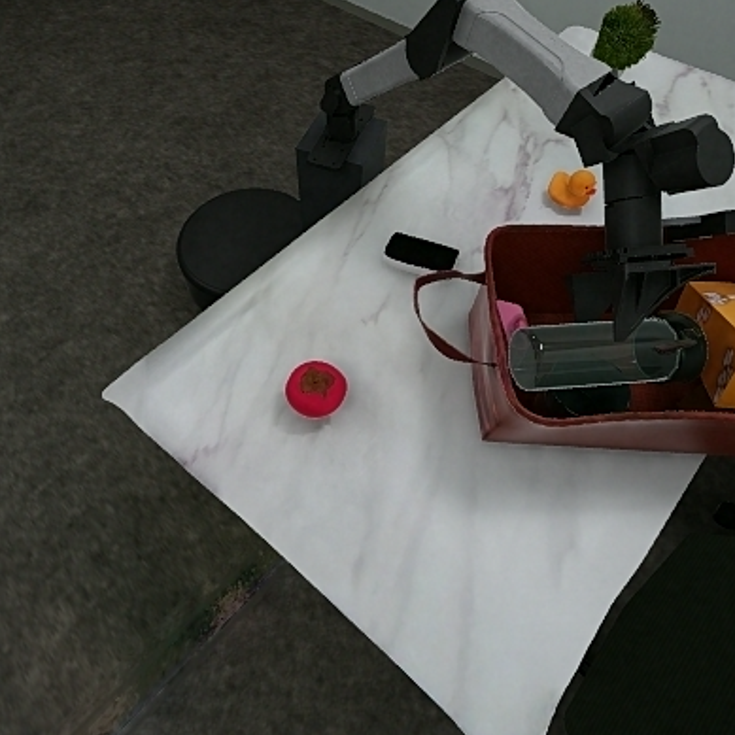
The red persimmon has a depth from the camera of 72 centimeters.
To grasp the red persimmon, the gripper must open about 8 centimeters.
